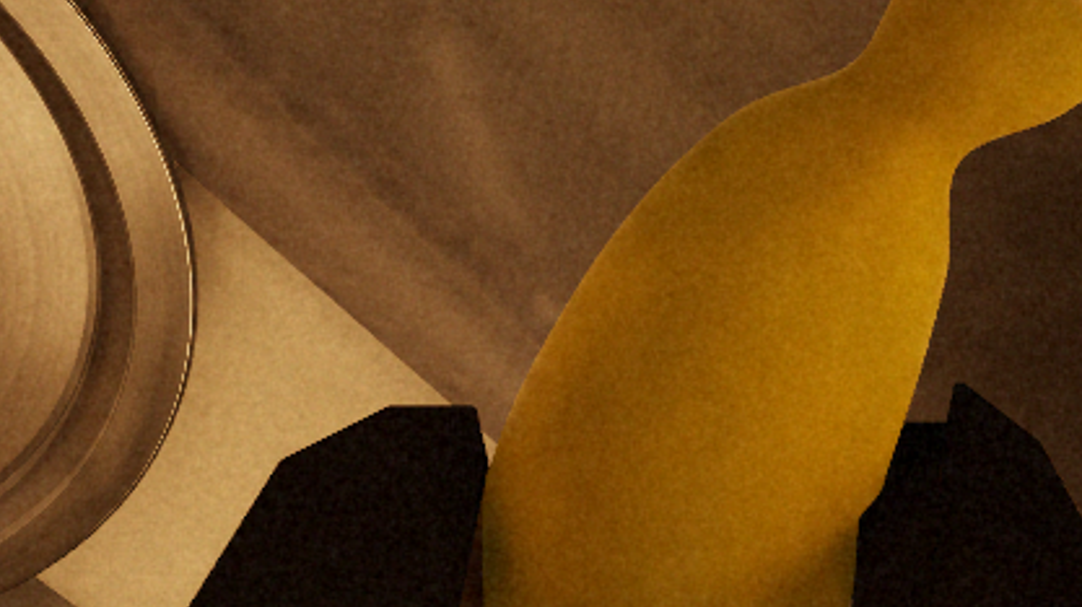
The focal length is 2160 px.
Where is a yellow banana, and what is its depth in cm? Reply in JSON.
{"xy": [782, 372], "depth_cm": 10.5}
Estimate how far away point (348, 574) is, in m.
0.111
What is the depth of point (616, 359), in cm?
10.8
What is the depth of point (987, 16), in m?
0.101
